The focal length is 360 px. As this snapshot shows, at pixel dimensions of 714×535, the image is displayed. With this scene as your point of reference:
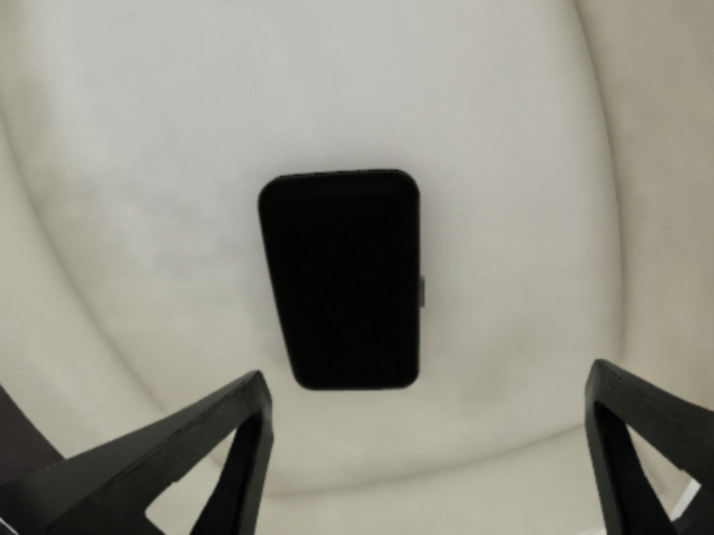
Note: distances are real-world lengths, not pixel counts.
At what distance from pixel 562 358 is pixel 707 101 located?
6.41 inches

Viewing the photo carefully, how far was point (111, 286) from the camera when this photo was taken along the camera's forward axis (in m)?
0.183

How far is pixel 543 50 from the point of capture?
0.382 feet

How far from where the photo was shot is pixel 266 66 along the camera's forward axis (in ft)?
0.426

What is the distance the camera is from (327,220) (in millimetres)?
135

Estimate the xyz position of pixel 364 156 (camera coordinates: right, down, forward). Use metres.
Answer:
(0.003, -0.046, 0.144)

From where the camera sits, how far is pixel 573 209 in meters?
0.145

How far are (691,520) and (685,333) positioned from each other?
0.825 ft

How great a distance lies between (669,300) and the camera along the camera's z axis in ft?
0.373

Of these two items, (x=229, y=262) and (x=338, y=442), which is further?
(x=338, y=442)

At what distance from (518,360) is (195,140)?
0.663 ft

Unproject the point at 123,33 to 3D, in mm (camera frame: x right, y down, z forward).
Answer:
(-117, -110, 122)

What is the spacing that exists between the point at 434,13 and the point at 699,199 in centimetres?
12.1

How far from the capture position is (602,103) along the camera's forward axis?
12.1cm

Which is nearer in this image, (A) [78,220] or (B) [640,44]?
(B) [640,44]

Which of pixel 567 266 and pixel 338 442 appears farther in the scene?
pixel 338 442

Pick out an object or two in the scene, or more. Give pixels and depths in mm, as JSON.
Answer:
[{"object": "black case", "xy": [313, 260], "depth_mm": 143}]

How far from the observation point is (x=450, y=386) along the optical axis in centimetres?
19.5
